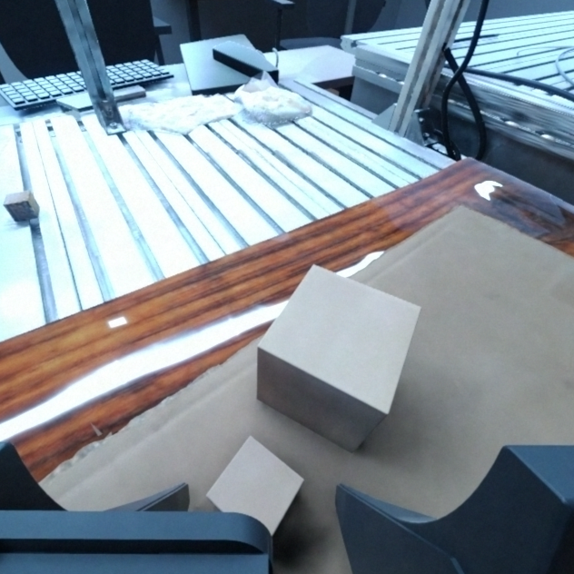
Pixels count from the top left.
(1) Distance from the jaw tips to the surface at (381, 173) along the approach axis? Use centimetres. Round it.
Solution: About 30 centimetres.
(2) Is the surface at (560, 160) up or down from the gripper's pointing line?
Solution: Up.
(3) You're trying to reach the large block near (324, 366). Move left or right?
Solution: Right.
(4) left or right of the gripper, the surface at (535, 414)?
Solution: Right.
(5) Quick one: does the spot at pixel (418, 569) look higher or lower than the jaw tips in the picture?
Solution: Lower.
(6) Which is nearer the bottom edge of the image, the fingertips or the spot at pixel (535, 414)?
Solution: The fingertips.
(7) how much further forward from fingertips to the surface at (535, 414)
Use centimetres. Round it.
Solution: About 4 centimetres.
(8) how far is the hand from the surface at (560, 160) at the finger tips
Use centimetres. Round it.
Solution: About 45 centimetres.
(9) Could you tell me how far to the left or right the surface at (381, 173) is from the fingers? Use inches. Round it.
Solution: Right by 6 inches.
